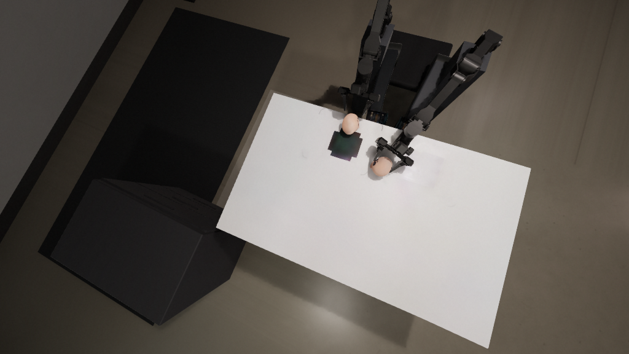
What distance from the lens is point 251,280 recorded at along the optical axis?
1.611 meters

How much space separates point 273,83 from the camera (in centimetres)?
189.8

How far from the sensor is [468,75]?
708mm

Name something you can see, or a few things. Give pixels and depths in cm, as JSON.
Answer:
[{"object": "rounded peach-colored toy", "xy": [386, 165], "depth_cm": 82.8}]

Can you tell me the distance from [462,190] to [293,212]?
2.563ft

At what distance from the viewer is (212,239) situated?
1.124m

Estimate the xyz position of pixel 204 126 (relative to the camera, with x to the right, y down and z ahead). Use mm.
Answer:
(-1117, -514, 1902)

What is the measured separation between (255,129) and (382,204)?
4.736ft

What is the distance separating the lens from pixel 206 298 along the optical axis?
1630mm

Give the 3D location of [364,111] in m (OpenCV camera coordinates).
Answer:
(0.230, -0.300, 0.862)

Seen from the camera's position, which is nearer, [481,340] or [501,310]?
[481,340]

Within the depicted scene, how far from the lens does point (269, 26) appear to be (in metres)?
2.017

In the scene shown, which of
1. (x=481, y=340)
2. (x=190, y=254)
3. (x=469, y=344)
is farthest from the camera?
(x=469, y=344)

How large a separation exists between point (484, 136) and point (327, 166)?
154.0cm

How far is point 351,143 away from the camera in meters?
0.944

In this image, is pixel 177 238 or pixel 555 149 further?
pixel 555 149

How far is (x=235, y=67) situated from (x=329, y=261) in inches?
82.51

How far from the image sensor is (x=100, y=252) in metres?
1.069
